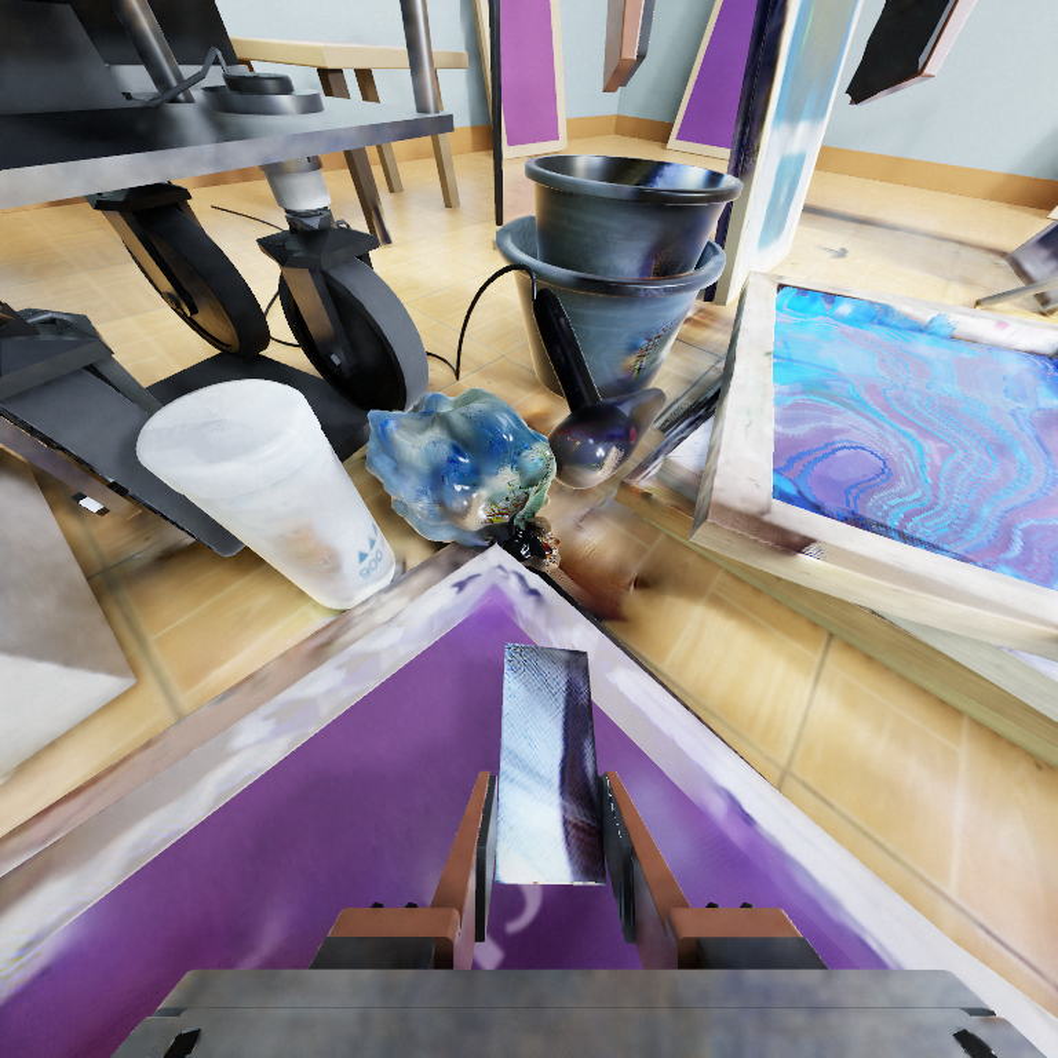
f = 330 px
**Tell me how wide the card seen at (533, 741) is. (in m) Format: JSON**
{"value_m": 0.041}

